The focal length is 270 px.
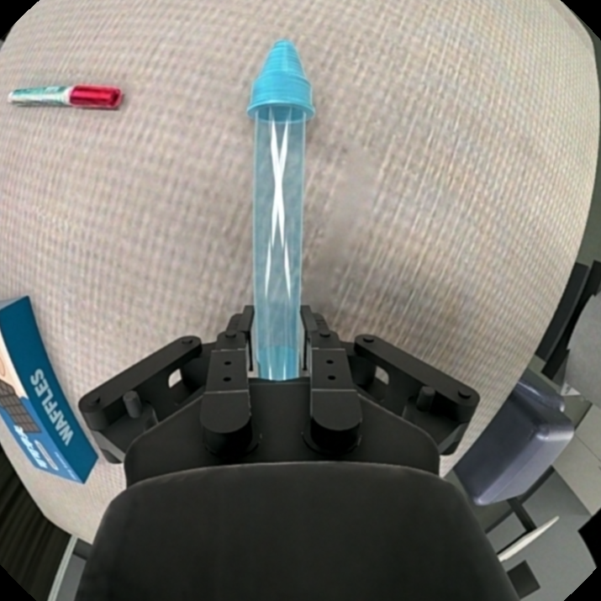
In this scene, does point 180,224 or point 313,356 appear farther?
point 180,224

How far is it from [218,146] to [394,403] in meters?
0.17

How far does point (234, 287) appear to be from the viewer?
0.603ft

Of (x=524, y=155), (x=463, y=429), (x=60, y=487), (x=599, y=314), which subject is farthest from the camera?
(x=60, y=487)

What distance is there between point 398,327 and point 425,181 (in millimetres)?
113

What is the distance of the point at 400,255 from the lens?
0.611 feet

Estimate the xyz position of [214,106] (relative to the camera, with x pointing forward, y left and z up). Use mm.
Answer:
(142, 56, 127)

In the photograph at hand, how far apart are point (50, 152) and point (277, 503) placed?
0.27 metres

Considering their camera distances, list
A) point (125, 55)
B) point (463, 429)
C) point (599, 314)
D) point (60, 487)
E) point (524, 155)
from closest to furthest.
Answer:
point (463, 429), point (125, 55), point (524, 155), point (599, 314), point (60, 487)

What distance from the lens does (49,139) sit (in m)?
0.13

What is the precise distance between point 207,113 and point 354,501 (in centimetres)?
19.8

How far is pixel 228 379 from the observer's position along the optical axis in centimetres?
7.8

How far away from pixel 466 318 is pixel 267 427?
0.21 meters

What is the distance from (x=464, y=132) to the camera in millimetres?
158

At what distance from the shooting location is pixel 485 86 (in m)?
0.14

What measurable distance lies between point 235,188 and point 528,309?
29.3 centimetres

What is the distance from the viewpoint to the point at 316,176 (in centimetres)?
16.4

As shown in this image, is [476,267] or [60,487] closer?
[476,267]

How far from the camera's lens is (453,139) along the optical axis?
16.0 cm

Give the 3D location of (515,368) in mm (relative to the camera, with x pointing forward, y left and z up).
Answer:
(240, -246, -77)

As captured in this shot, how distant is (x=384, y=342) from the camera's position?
11.1 cm

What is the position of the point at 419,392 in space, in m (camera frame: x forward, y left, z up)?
(0.085, -0.041, -0.032)

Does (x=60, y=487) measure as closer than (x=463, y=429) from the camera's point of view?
No
